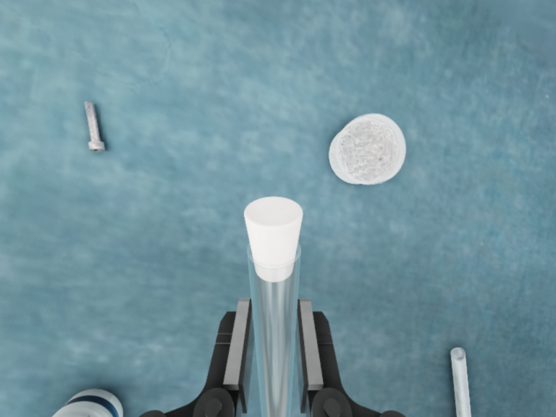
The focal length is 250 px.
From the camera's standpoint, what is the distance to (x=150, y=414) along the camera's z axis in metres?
0.074

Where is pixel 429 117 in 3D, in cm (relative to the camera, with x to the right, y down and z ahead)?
(16.1, -9.6, 26.1)

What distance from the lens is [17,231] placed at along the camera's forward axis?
218 mm

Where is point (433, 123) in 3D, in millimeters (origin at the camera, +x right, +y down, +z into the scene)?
(165, -90, 261)

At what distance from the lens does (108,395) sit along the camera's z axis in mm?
230

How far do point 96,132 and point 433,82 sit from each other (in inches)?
13.08

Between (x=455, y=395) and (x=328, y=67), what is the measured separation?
379 mm

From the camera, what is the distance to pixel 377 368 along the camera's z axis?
0.267 metres

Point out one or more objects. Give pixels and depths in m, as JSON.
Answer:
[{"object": "clear jar", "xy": [332, 154], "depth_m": 0.235}, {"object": "clear test tube", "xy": [279, 291], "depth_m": 0.090}, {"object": "silver metal bolt", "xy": [98, 145], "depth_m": 0.214}, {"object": "white cap", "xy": [284, 224], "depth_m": 0.076}]

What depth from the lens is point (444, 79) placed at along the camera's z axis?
10.27 inches

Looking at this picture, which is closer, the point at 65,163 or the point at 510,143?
the point at 65,163

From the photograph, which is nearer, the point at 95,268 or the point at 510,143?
the point at 95,268

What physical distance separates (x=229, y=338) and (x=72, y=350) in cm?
22.8

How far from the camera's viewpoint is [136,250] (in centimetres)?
23.1

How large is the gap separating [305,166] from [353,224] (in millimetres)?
79

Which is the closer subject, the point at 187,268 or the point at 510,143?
the point at 187,268

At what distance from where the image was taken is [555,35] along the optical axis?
0.274 metres

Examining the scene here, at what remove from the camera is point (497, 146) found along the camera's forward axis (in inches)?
10.71
